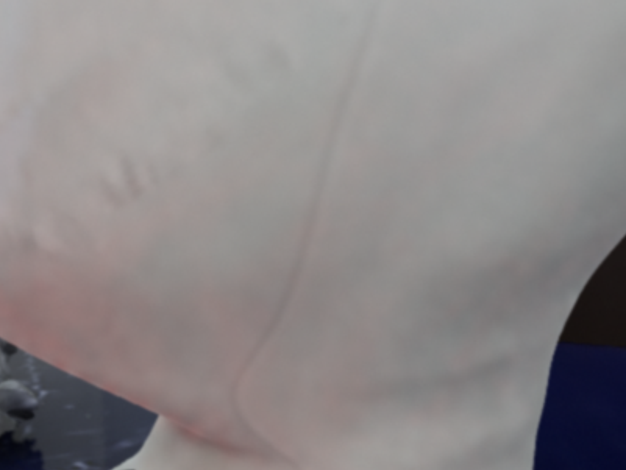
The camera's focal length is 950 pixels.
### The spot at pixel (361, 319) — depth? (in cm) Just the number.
19.4

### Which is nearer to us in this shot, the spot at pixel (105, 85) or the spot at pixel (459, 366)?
spot at pixel (105, 85)

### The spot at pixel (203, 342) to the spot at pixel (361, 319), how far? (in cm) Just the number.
3.4

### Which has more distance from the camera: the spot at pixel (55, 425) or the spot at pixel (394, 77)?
spot at pixel (55, 425)

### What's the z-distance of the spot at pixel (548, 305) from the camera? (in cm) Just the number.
21.6

